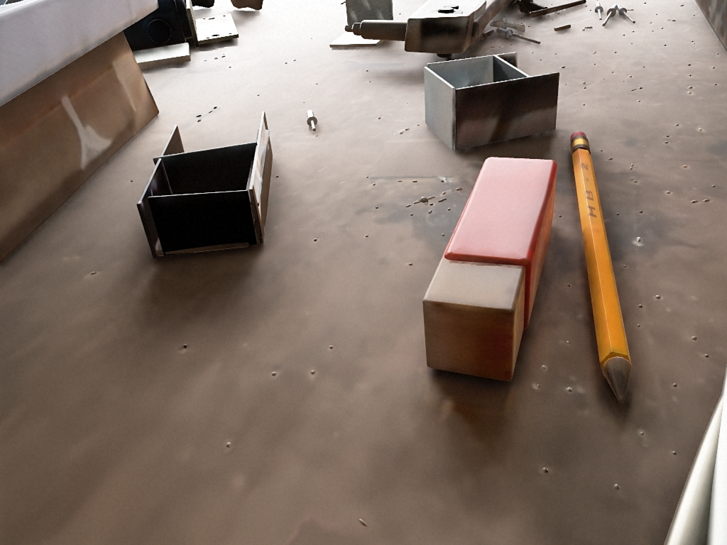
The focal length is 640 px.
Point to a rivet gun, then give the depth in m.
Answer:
(458,20), 0.416 m

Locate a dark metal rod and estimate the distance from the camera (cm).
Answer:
(529, 8), 51.3 cm

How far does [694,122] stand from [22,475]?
315 millimetres

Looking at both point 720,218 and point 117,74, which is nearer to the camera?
point 720,218

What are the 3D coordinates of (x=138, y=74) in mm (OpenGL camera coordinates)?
(-137, 121, -389)

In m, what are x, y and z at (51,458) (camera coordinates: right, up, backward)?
(-0.085, -0.051, -0.174)

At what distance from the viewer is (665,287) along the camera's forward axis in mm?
207

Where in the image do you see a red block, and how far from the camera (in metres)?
(476, 268), 0.183 metres

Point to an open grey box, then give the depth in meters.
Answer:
[475,83], 0.343 meters

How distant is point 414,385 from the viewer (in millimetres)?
182

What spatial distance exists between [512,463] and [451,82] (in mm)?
235

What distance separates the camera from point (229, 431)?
0.575 feet

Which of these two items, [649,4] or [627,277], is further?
[649,4]

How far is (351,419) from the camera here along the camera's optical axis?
17.4cm

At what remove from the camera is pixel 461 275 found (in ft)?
0.593

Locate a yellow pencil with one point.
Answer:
(604, 281)

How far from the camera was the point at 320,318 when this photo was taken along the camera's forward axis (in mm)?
213

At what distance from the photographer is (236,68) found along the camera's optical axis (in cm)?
48.0

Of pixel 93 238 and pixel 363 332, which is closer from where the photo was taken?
pixel 363 332

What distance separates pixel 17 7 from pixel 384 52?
26.8 cm

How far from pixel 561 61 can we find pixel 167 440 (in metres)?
0.348

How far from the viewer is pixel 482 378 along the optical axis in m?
0.182
